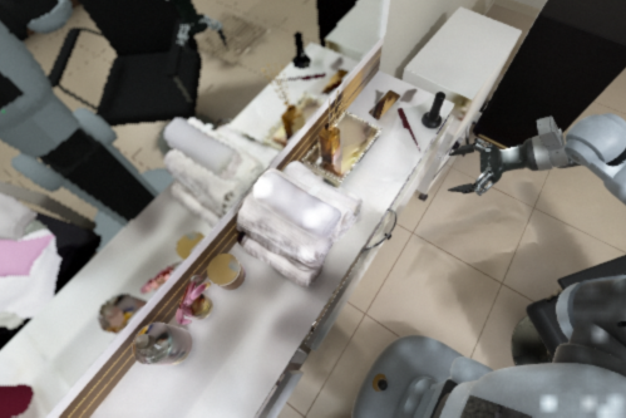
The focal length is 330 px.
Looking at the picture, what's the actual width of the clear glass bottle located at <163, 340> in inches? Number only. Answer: 3.3
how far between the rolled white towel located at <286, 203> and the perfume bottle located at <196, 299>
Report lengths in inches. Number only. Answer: 12.2
